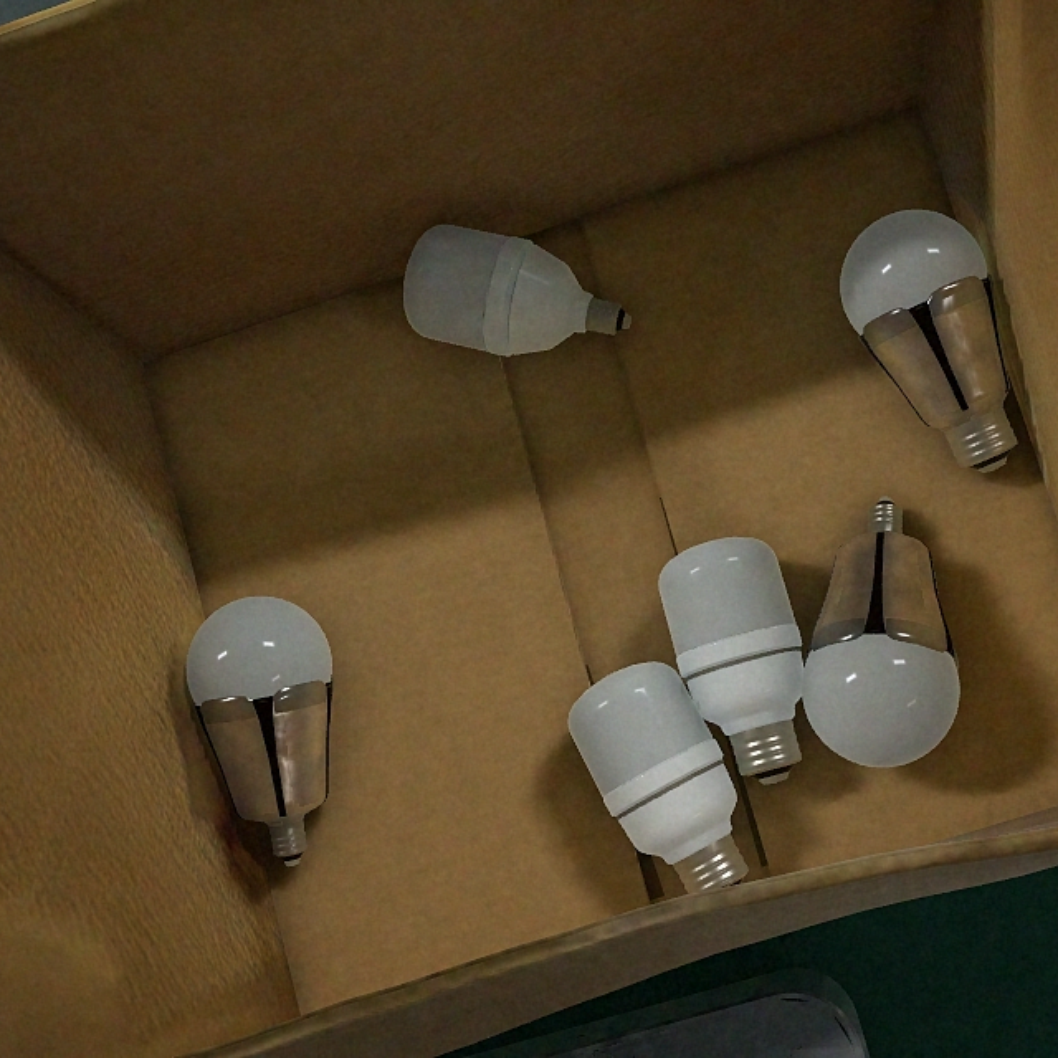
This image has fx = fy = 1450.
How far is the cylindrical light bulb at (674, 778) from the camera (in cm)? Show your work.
Real size ≈ 4.8 cm
Endpoints: (610, 811), (722, 755)
Size in pixels = √((722 - 610)² + (811 - 755)²) = 125 px
Depth = focal length × real size / size in pixels = 1450 × 4.8 / 125 = 55.7 cm
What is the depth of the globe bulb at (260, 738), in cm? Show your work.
Real size ≈ 9.0 cm
Endpoints: (260, 597), (260, 821)
Size in pixels = 821 - 597 = 224 px
Depth = focal length × real size / size in pixels = 1450 × 9.0 / 224 = 58.3 cm
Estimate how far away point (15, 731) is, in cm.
45.5
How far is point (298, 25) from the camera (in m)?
0.467
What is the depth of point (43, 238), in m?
0.542
